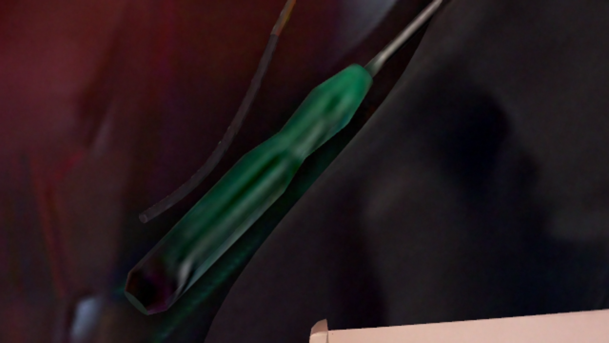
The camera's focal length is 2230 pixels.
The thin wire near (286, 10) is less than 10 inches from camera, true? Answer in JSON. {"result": false}
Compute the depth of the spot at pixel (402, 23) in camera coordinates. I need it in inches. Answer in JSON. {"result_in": 22.5}
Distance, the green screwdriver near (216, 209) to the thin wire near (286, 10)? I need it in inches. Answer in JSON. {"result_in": 2.5}
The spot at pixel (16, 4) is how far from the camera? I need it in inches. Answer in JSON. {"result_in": 22.4}
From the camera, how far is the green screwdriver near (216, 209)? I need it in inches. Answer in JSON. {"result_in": 21.1}
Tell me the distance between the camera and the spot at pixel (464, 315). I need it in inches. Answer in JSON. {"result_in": 19.6}
